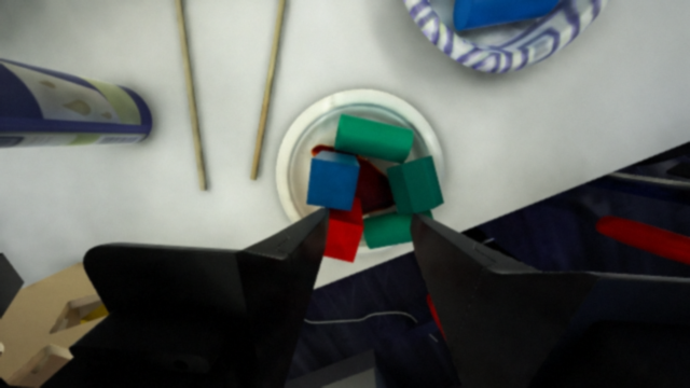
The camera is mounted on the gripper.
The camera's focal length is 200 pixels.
Is the gripper lined up with the blue block at (x=333, y=179) to within 10 mm?
a. Yes
b. No
-> b
For alignment with the green cylinder at (x=388, y=140), would you move the gripper left or right?
a. right
b. left
-> a
Estimate the sideways and vertical offset of the purple spray bottle at (x=86, y=109) from the gripper's line of sight.
a. right by 191 mm, up by 54 mm
b. left by 191 mm, up by 54 mm
c. left by 191 mm, down by 54 mm
d. right by 191 mm, down by 54 mm
-> b
Estimate the sideways and vertical offset of the green prism block at (x=423, y=181) from the gripper's line of sight.
a. left by 44 mm, up by 3 mm
b. right by 44 mm, up by 3 mm
-> b
Given the gripper's current pointing direction, how far ahead of the fingertips is the wooden skewer at (x=183, y=39)?
a. 197 mm
b. 102 mm
-> b
By how much, and which way, is the wooden skewer at (x=183, y=39) off to the side of the gripper?
a. left by 151 mm
b. right by 151 mm
-> a
